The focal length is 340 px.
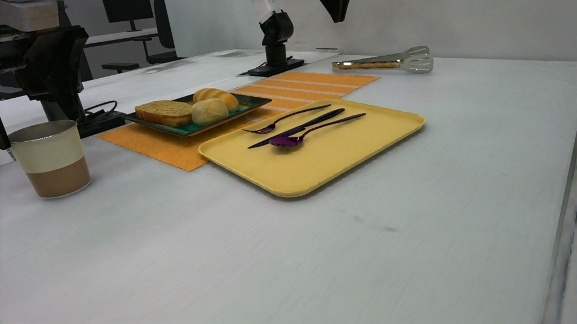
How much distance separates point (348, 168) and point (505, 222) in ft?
0.567

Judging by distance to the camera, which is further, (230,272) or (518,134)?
(518,134)

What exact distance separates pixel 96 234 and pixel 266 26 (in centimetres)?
80.6

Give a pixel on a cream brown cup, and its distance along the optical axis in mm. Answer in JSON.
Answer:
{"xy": [45, 162], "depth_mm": 411}

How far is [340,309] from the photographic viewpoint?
24.7cm

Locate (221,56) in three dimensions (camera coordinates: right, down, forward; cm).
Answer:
(-28.3, -44.3, 144.5)

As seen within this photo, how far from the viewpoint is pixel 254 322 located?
0.243 meters

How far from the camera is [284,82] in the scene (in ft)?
2.938

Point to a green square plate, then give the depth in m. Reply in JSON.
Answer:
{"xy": [249, 103], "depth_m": 0.685}

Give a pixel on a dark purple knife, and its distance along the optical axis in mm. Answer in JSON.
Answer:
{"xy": [303, 126], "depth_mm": 571}

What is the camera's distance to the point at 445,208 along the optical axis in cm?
34.5

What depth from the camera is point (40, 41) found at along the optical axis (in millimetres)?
396

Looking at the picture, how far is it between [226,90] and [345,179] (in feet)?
1.837

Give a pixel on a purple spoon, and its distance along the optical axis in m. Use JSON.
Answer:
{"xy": [287, 143], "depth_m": 0.512}

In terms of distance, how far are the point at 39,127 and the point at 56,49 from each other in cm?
10.5

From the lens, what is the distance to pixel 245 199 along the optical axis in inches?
15.53

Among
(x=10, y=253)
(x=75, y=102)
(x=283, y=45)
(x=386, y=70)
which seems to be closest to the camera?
(x=10, y=253)

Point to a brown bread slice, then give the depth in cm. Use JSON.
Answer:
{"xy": [172, 113], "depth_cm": 61.8}

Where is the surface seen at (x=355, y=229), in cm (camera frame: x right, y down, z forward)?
(6.3, 6.4, 32.7)

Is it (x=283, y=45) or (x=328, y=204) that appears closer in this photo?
(x=328, y=204)

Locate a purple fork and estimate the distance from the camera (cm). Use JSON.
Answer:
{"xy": [262, 131], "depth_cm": 56.8}

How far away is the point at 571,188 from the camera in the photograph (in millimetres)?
395

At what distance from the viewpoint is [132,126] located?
2.214ft
